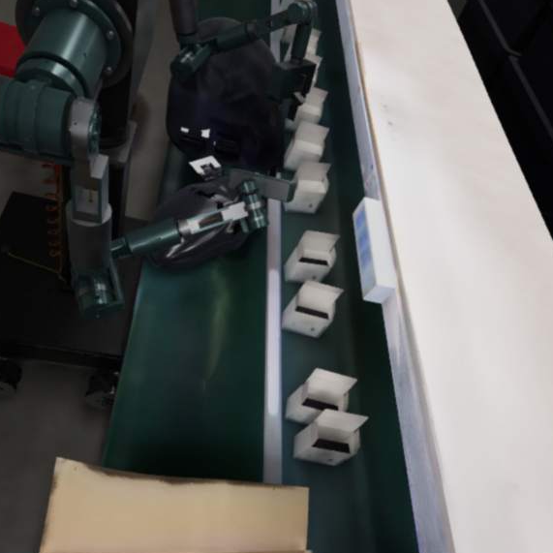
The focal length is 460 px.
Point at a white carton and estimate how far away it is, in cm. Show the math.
Position in the image: (314, 170)
Edge pixels: (298, 211), (319, 162)
Apparent size = √((319 − 298)² + (211 − 162)²) = 53 px
Actual size ≈ 16.4 cm
Distance from the camera = focal length × actual size / apparent size = 460 × 16.4 / 53 = 142.3 cm
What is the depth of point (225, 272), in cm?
124.1
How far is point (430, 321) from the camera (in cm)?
69.4
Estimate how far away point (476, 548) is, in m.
0.522
